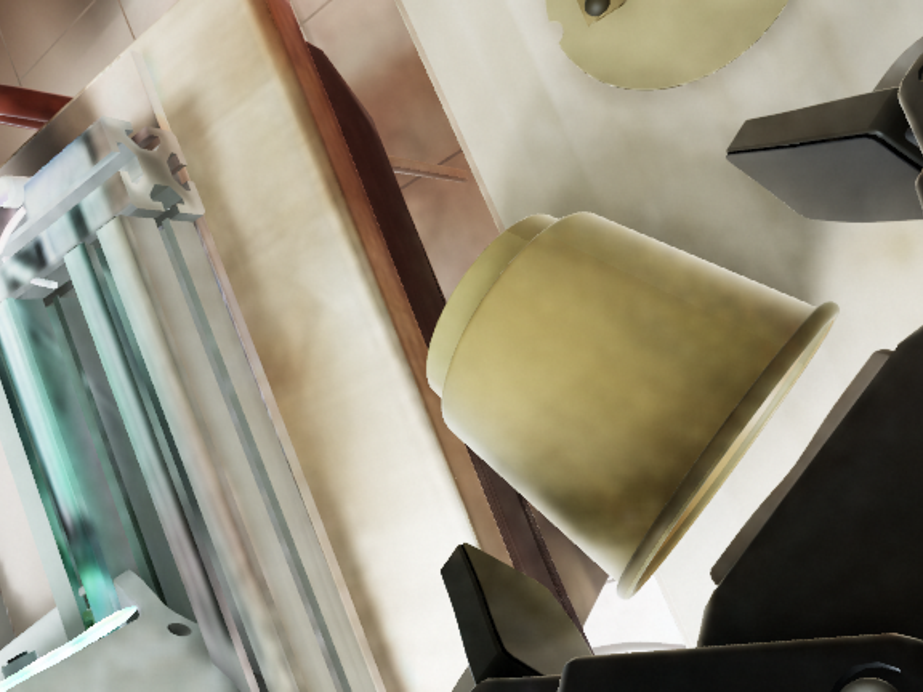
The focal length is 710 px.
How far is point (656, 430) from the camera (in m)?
0.12
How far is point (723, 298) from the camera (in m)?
0.12
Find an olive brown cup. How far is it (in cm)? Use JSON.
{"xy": [619, 386], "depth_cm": 12.2}
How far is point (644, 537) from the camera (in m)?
0.12
